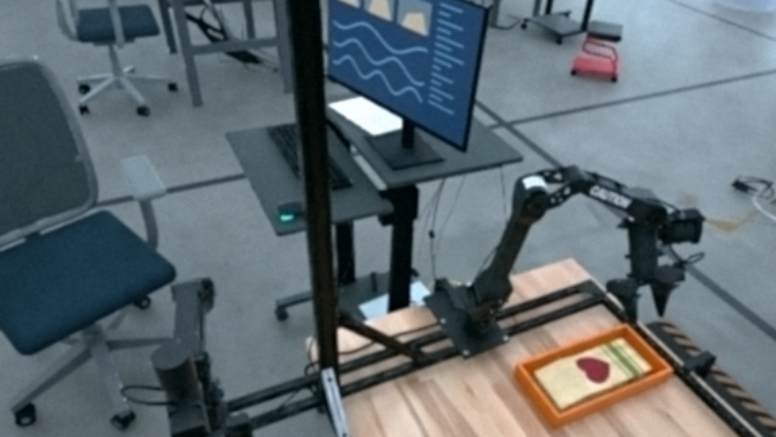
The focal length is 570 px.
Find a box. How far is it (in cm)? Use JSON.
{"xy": [550, 411], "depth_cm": 115.0}
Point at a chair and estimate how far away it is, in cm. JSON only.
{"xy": [69, 260], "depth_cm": 186.0}
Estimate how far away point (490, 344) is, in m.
1.296
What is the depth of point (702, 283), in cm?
283.2
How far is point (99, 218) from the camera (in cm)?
204.0
